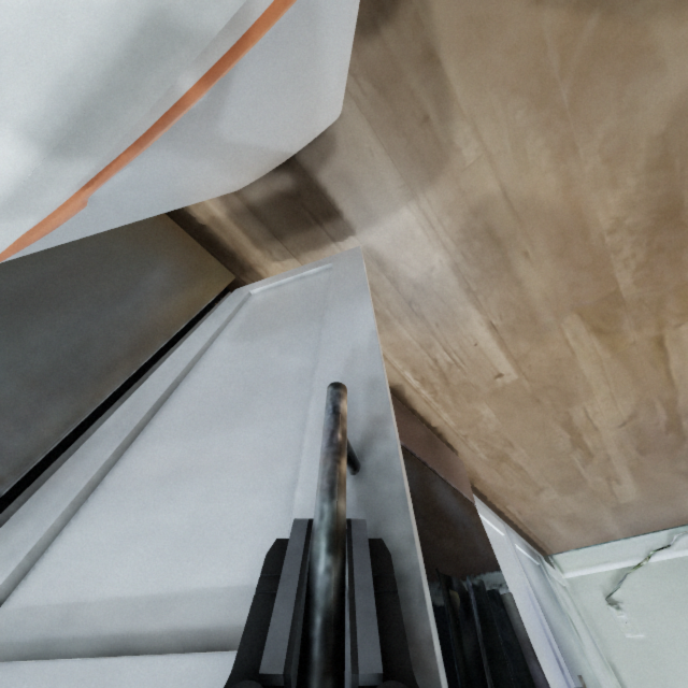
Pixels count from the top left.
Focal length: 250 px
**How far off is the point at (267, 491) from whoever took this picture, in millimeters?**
147

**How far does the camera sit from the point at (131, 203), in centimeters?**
20.8

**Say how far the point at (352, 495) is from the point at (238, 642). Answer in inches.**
2.6

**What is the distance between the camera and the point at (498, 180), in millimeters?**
554

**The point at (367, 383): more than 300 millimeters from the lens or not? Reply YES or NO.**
NO

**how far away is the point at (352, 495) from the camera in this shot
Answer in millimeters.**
121

